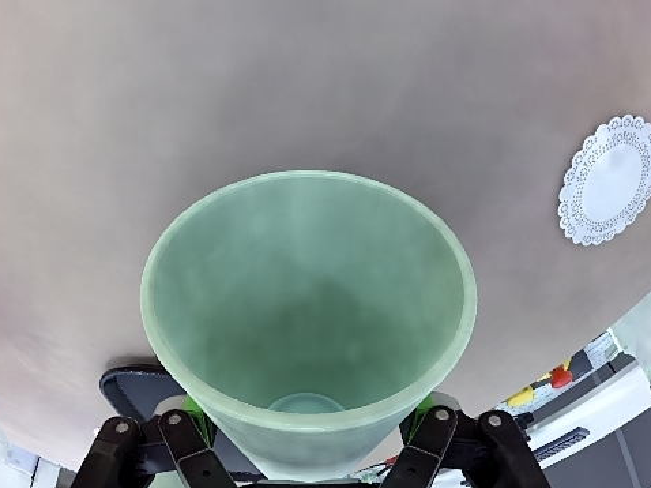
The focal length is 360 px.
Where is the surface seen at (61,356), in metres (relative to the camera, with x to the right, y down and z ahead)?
(-0.252, 0.107, 0.270)

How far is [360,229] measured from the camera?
131 mm

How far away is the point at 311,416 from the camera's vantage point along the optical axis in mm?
61

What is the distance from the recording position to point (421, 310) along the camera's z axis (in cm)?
11.8

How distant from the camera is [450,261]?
9.9cm

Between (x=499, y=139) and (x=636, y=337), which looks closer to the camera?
(x=499, y=139)

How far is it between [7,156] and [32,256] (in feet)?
0.264

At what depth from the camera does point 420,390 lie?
2.58 inches

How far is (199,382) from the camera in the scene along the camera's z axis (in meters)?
0.064

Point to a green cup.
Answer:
[283,259]

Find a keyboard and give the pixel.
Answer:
(548, 451)

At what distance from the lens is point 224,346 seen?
5.52 inches

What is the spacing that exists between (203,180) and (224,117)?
36mm

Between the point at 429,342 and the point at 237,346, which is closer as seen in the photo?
the point at 429,342

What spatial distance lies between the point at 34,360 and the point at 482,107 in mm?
441

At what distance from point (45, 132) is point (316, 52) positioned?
0.474 ft

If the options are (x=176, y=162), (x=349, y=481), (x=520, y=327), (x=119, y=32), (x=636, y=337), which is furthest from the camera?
(x=636, y=337)

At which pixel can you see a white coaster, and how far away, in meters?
[598, 188], 0.186 meters

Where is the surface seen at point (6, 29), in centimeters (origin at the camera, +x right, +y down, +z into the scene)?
(-15.2, -11.0, 10.4)

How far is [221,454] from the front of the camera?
0.416 meters
